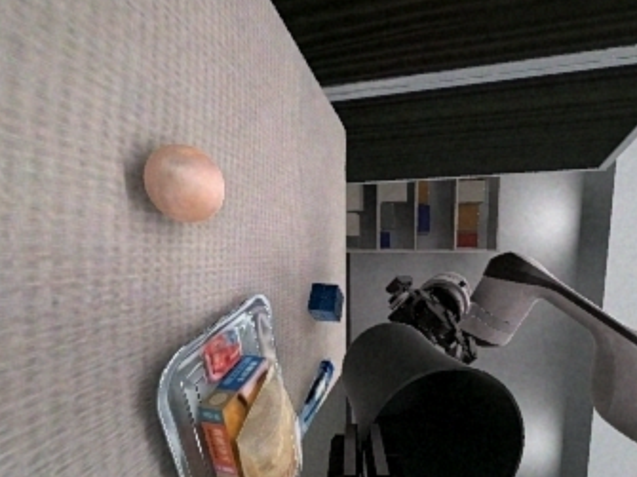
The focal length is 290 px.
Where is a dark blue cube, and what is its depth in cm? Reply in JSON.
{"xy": [322, 306], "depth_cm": 56.4}
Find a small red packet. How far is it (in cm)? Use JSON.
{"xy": [225, 343], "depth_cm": 30.6}
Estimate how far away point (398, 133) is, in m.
1.18
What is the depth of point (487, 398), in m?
0.17
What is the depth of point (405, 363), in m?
0.16
